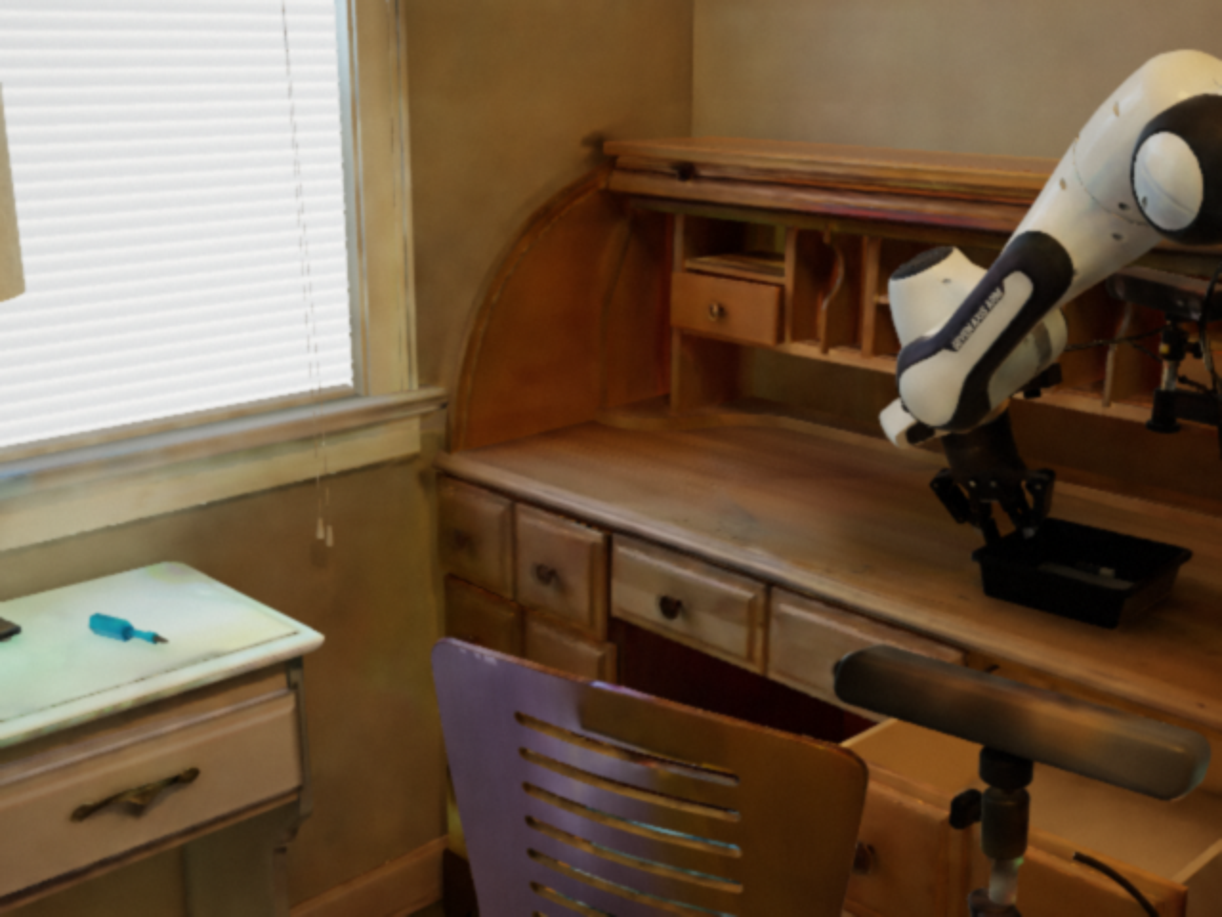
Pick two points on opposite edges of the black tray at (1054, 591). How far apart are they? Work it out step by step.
Physical span ≈ 20.2 cm
Edges: (978, 549), (1168, 593)
Apparent span = √((1168 − 978)² + (593 − 549)²) = 195 px
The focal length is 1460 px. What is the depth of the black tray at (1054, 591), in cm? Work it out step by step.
Depth = focal length × physical span ÷ apparent span = 1460 × 20.2 ÷ 195 = 151.2 cm
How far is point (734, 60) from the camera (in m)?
2.34
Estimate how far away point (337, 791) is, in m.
2.19
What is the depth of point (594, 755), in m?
1.25
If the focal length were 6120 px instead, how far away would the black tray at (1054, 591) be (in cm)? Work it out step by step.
Depth = focal length × physical span ÷ apparent span = 6120 × 20.2 ÷ 195 = 634.0 cm
